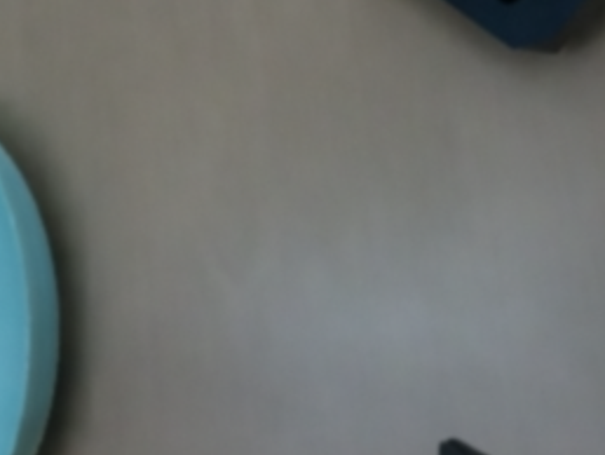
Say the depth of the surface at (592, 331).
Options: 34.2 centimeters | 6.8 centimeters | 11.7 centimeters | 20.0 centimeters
20.0 centimeters

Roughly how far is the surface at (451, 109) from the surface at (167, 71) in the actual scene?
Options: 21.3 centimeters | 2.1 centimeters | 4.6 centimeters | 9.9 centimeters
9.9 centimeters

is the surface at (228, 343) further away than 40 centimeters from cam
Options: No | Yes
No

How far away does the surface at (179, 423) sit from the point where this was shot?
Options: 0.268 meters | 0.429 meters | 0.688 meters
0.268 meters

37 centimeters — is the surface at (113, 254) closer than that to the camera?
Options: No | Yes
Yes

